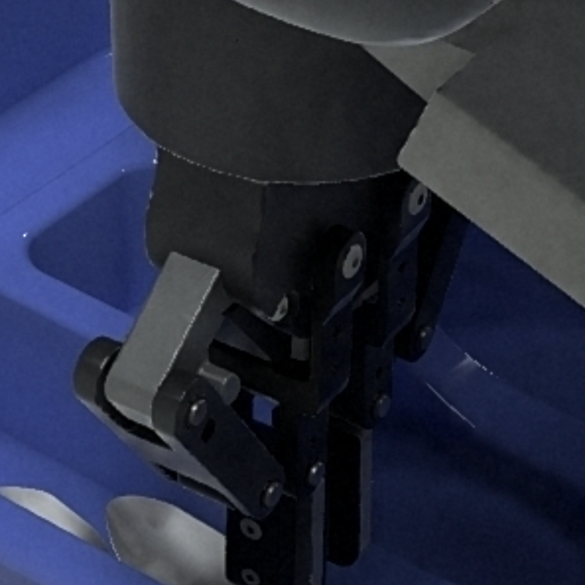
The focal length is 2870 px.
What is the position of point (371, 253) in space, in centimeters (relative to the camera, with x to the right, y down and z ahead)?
(1.6, -0.8, 58.9)

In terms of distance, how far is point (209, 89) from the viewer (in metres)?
0.527

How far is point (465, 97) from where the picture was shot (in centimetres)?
46.4

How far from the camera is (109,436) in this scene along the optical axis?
2.220ft

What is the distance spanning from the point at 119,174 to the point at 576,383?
0.415ft

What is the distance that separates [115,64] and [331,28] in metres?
0.176

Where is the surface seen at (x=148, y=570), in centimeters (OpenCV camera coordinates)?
(-3.3, 6.4, 65.6)

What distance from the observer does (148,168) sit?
2.380 ft

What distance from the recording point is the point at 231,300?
0.557 meters

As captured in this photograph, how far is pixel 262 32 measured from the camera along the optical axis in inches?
20.30

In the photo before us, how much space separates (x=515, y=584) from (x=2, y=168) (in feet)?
0.697

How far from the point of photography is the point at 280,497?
0.606 metres

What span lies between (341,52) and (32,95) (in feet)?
1.033

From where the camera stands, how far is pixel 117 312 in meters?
0.674

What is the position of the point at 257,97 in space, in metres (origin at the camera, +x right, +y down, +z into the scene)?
(-0.006, -0.036, 0.524)

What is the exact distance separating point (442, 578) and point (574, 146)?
0.697 feet

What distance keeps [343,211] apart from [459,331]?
0.573 ft

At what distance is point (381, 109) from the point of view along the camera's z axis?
0.528 metres
